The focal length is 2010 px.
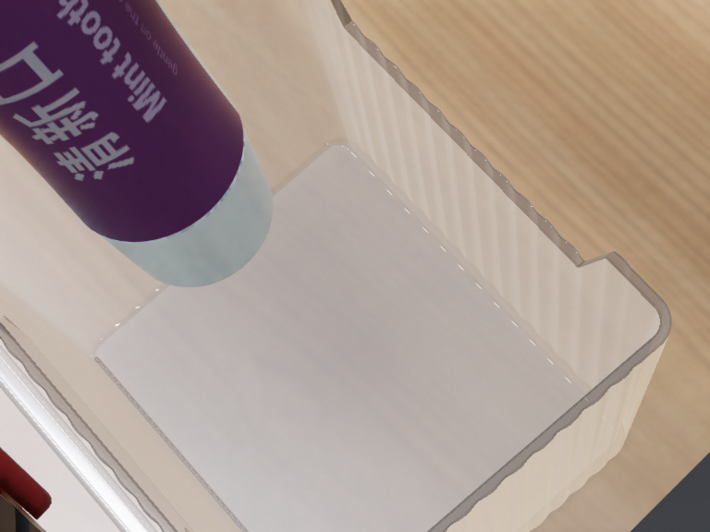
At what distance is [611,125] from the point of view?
1.481ft

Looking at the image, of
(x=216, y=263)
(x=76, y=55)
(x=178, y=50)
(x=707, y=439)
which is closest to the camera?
(x=76, y=55)

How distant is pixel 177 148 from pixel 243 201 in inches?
0.92

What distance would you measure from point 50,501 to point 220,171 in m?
0.137

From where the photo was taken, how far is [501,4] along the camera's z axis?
1.519ft

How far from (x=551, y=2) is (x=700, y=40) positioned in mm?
35

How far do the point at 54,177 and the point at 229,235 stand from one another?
0.115 ft

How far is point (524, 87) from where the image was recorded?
0.457 metres

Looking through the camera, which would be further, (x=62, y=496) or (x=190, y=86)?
(x=62, y=496)

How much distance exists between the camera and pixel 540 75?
457 mm

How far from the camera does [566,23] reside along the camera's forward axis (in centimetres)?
46.0

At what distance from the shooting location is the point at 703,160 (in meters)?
0.447

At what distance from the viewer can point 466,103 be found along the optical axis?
45.7 centimetres

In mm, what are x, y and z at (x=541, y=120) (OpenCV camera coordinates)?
(42, -33, 454)

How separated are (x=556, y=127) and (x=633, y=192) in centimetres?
2.3

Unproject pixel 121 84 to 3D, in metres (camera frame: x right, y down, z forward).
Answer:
(-0.033, -0.026, 0.283)

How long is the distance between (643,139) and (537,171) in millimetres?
25

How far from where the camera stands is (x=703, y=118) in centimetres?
44.9

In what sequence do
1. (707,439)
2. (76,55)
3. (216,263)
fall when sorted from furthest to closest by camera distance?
(707,439), (216,263), (76,55)

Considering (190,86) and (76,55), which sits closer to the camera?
(76,55)

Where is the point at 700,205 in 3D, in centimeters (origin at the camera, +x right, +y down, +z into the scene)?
(7.6, -1.3, 44.4)

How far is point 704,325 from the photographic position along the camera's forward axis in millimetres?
436
